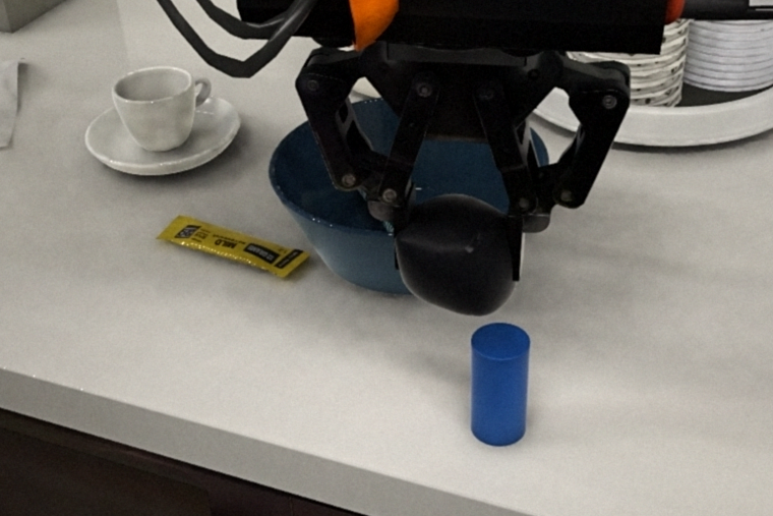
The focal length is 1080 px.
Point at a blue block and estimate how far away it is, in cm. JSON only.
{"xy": [500, 356], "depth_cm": 53.3}
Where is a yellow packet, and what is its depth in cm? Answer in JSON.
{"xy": [274, 259], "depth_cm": 70.9}
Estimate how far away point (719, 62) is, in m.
0.820
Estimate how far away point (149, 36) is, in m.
1.038
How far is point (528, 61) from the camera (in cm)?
43.1
